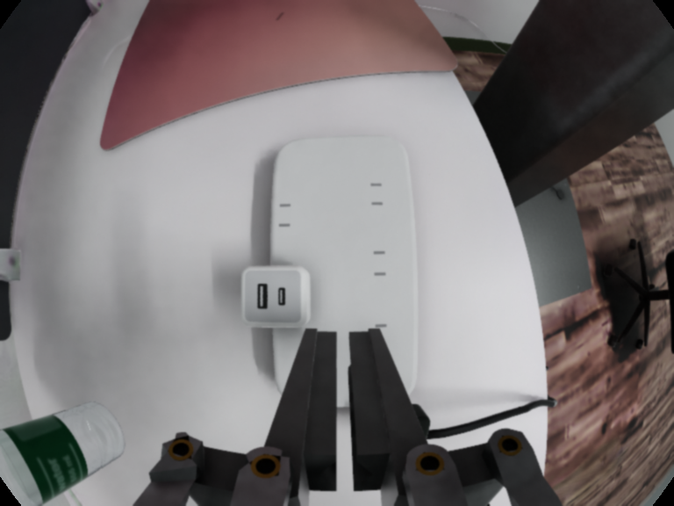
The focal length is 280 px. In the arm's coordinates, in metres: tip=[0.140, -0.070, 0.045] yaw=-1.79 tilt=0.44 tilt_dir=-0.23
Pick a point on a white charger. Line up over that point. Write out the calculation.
White charger: pixel (281, 306)
Where the gripper would land: (340, 338)
Gap right in the picture ≈ -0.030 m
Gap up in the picture ≈ 0.019 m
Picture right, in the arm's axes = (cos(yaw), sin(yaw)) = (cos(-1.79), sin(-1.79)) = (-0.217, -0.976)
Picture up, in the arm's axes = (-sin(yaw), cos(yaw)) = (0.976, -0.217)
Move = gap right × picture right + gap up × picture up = -0.030 × (-0.217, -0.976) + 0.019 × (0.976, -0.217) = (0.025, 0.025) m
Goal = tip + move = (0.140, -0.070) + (0.025, 0.025) = (0.165, -0.045) m
Distance to move = √(0.025² + 0.025²) = 0.035 m
Lined up already (within 0.02 m)? 0.035 ≥ 0.02, so no
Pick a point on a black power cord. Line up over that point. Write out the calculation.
Black power cord: pixel (453, 430)
Where the gripper would land: (340, 338)
Gap right in the picture ≈ 0.066 m
Gap up in the picture ≈ -0.059 m
Picture right, in the arm's axes = (cos(yaw), sin(yaw)) = (cos(-1.79), sin(-1.79)) = (-0.217, -0.976)
Picture up, in the arm's axes = (-sin(yaw), cos(yaw)) = (0.976, -0.217)
Move = gap right × picture right + gap up × picture up = 0.066 × (-0.217, -0.976) + (-0.059) × (0.976, -0.217) = (-0.072, -0.052) m
Goal = tip + move = (0.140, -0.070) + (-0.072, -0.052) = (0.068, -0.122) m
Distance to move = √((-0.072)² + (-0.052)²) = 0.089 m
Lined up already (within 0.02 m)? 0.089 ≥ 0.02, so no
